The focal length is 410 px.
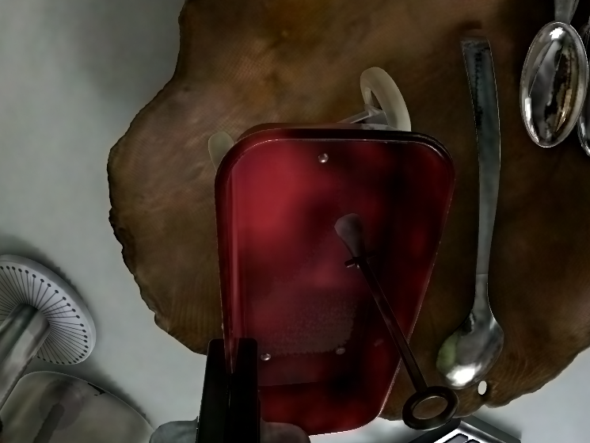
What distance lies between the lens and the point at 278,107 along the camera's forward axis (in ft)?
0.504

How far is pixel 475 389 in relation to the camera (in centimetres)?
18.3

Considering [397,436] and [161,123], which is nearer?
[161,123]

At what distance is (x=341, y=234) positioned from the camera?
0.339ft

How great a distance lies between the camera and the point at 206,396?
91 mm

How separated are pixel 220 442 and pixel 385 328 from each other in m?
0.055

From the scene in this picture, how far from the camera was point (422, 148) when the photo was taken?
0.267ft

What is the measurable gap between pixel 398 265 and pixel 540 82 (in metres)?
0.102

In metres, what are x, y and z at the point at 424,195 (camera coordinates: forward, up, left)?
(0.088, 0.006, -0.029)

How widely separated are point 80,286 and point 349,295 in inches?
7.79

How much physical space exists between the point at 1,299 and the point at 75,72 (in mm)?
182

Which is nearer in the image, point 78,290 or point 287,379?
point 287,379

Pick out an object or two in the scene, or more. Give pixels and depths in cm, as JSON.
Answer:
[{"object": "red toy wagon", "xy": [379, 206], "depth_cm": 10.1}, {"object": "spoon", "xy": [466, 364], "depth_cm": 16.5}, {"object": "measuring spoons", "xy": [547, 78], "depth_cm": 13.4}, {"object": "white round disc", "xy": [45, 292], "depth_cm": 23.1}]

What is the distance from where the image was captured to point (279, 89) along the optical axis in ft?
0.489

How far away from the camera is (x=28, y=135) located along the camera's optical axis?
0.186 metres

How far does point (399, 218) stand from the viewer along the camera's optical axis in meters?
0.100

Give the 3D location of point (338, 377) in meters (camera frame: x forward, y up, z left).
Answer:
(0.134, -0.053, -0.016)

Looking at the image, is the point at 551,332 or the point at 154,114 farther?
the point at 551,332
